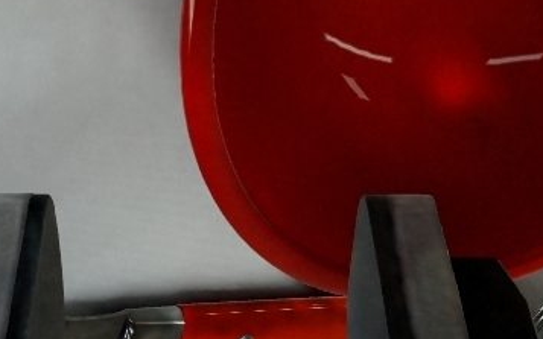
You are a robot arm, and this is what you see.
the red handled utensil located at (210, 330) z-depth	11.2 inches.
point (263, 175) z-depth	8.1 inches.
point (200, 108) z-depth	6.7 inches.
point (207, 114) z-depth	6.8 inches.
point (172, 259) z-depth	10.9 inches.
